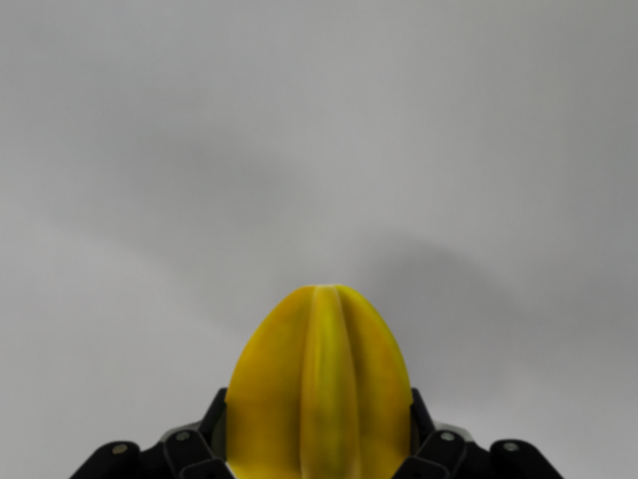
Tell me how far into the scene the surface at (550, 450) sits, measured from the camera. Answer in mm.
283 mm
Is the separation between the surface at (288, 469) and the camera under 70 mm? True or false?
false
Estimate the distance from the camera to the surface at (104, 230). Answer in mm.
279 mm
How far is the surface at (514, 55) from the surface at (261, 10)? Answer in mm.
152 mm
